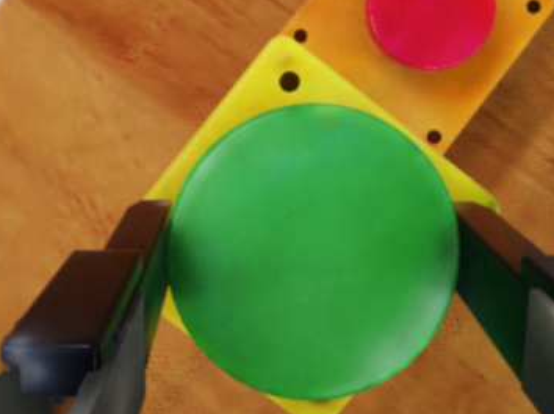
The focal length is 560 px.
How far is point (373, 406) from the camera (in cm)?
25.3
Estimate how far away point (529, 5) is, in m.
0.190
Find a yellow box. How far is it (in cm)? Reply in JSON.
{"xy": [362, 275], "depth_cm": 10.8}
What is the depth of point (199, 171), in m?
0.111
